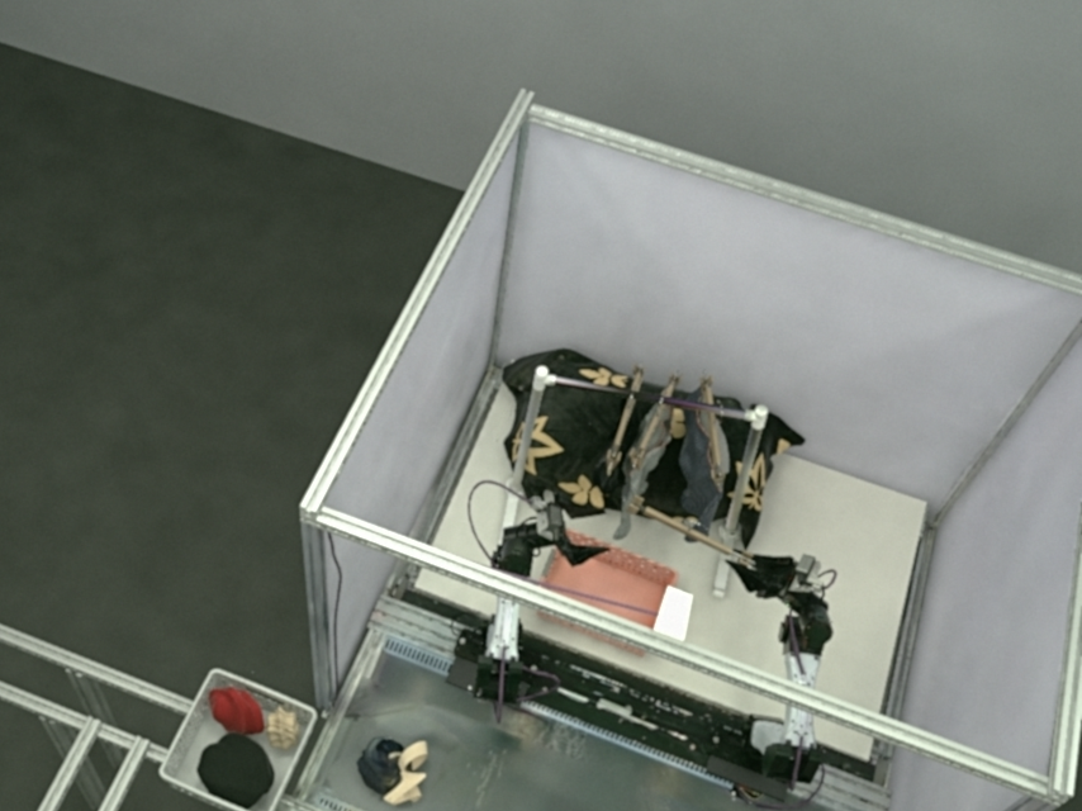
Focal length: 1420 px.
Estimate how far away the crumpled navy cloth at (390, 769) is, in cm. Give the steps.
Actual span ~ 15.1 cm
Edge pixels: (357, 765), (425, 775)
Span in the image = sqrt((425 - 357)**2 + (775 - 765)**2) = 69 px
Distance from the camera = focal length * actual span / span in the image = 1420 * 15.1 / 69 = 310.8 cm
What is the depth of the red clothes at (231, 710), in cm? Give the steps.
Actual span ~ 11.0 cm
Edge pixels: (210, 710), (260, 710)
Span in the image = 260 - 210 = 50 px
Distance from the camera = focal length * actual span / span in the image = 1420 * 11.0 / 50 = 312.4 cm
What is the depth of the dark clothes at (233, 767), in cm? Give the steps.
Actual span ~ 15.9 cm
Edge pixels: (211, 742), (260, 797)
Span in the image = sqrt((260 - 211)**2 + (797 - 742)**2) = 74 px
Distance from the camera = focal length * actual span / span in the image = 1420 * 15.9 / 74 = 305.1 cm
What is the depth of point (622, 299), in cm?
338.2
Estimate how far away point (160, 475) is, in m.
4.373
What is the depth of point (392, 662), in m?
3.274
